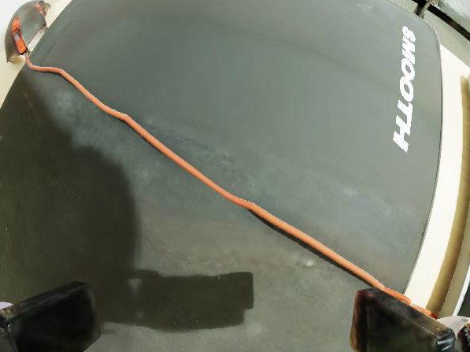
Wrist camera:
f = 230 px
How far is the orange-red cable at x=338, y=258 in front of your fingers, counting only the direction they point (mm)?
Around 38mm.
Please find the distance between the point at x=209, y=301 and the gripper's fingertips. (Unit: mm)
Around 51mm.
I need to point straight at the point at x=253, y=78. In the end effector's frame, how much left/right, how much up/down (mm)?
Right 15mm, up 115mm.
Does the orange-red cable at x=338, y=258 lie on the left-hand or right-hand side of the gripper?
Right.
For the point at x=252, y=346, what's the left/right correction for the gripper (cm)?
Right 1.3cm.
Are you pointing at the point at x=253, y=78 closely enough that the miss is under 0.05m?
No.
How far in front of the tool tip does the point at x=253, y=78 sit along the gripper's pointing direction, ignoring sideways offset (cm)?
Around 5.1cm.
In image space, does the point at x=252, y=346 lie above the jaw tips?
No.
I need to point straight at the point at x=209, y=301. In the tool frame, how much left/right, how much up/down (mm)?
Left 11mm, down 17mm.
